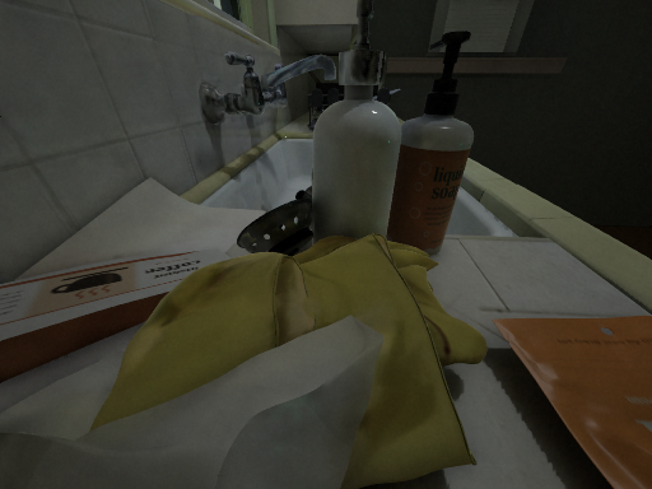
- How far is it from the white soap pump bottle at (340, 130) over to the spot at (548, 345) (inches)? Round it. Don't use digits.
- Seven inches
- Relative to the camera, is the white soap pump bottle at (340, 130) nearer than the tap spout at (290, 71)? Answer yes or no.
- Yes
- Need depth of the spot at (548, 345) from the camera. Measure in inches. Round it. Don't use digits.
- Five inches
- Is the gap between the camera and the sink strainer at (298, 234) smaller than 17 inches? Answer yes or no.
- Yes
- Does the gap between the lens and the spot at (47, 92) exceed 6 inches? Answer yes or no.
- Yes
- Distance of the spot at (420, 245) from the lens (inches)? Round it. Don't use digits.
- Nine inches
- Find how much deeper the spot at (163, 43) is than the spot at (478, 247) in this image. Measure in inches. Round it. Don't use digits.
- Three inches
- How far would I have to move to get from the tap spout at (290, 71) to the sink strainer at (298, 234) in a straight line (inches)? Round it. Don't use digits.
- Nineteen inches
